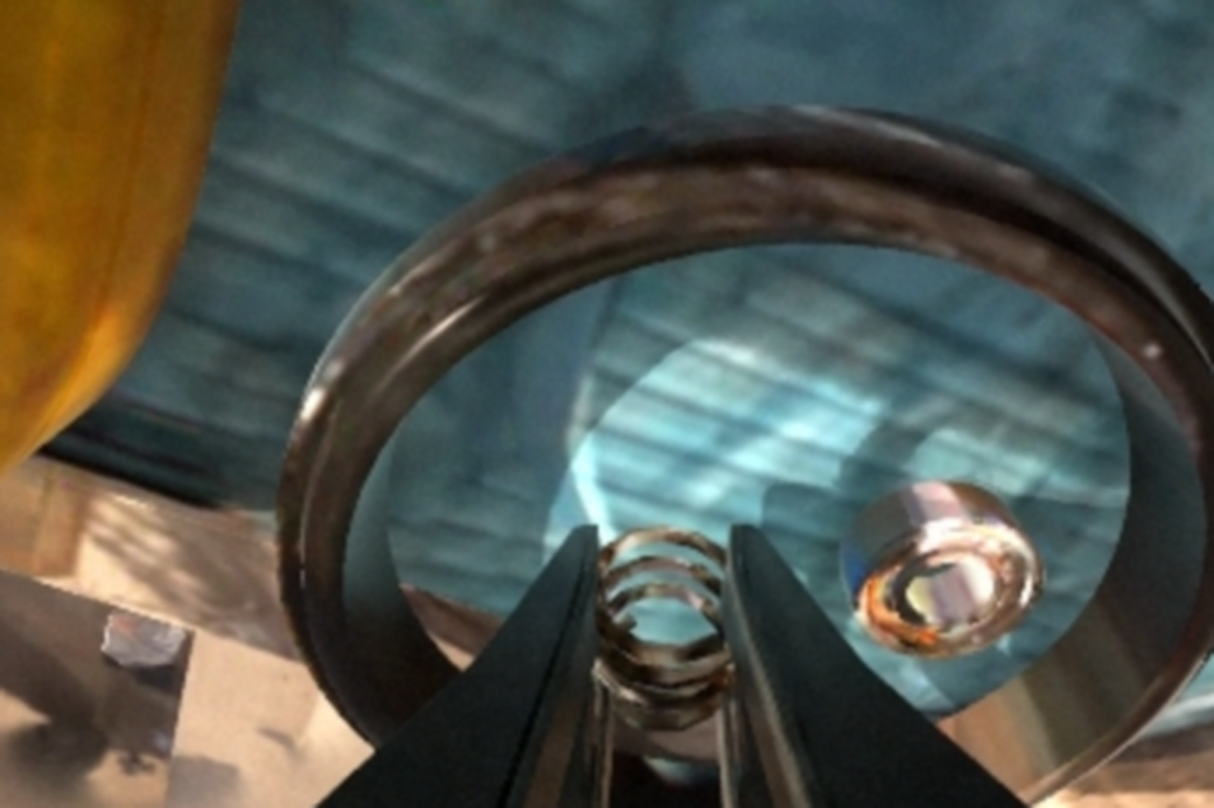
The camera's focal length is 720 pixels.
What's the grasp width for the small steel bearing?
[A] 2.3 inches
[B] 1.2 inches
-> [B]
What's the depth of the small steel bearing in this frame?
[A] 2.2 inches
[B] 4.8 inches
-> [B]
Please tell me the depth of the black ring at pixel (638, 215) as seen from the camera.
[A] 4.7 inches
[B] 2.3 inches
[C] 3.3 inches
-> [C]
